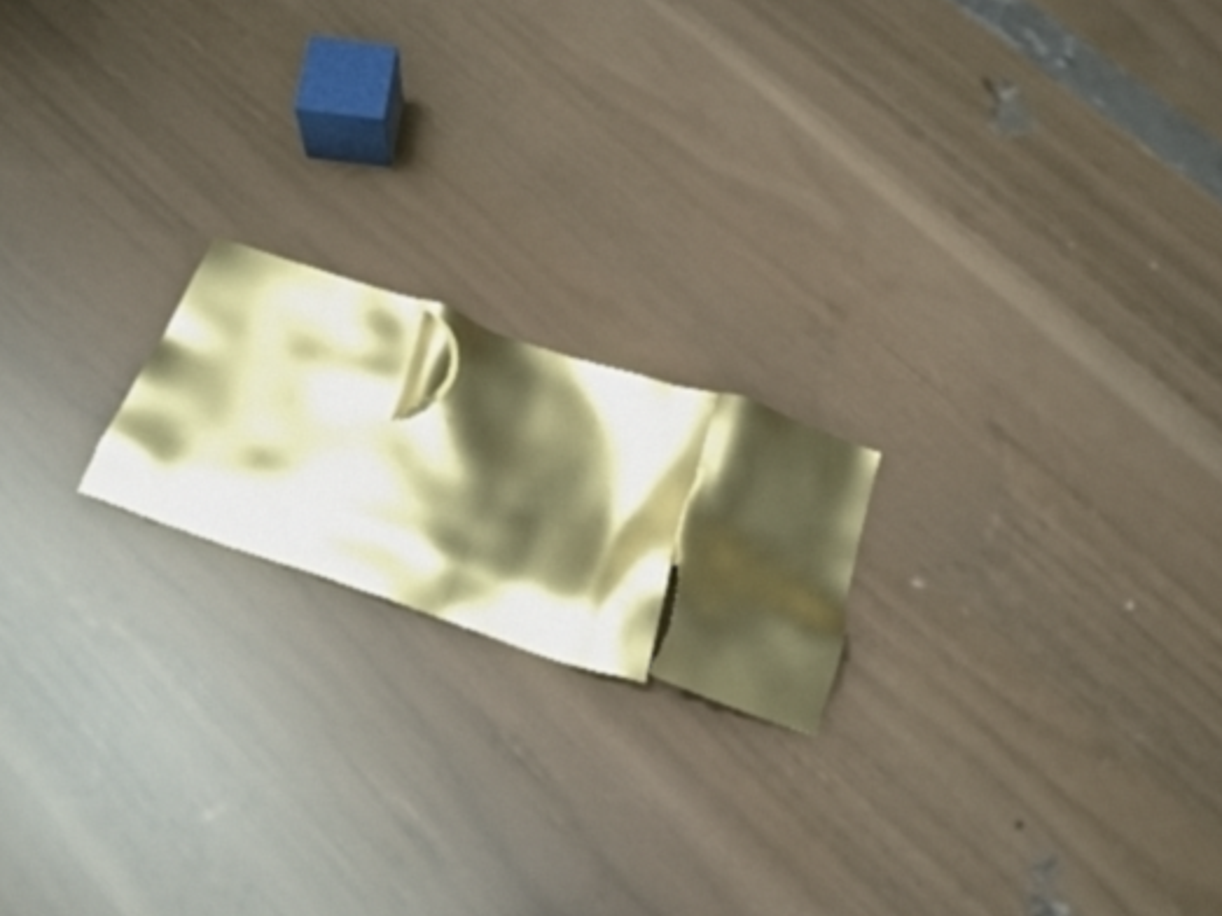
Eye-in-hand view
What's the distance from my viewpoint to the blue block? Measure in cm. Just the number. 38
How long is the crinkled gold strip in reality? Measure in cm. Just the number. 20
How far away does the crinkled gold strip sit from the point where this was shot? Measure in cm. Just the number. 35
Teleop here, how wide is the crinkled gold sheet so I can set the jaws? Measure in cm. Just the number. 3
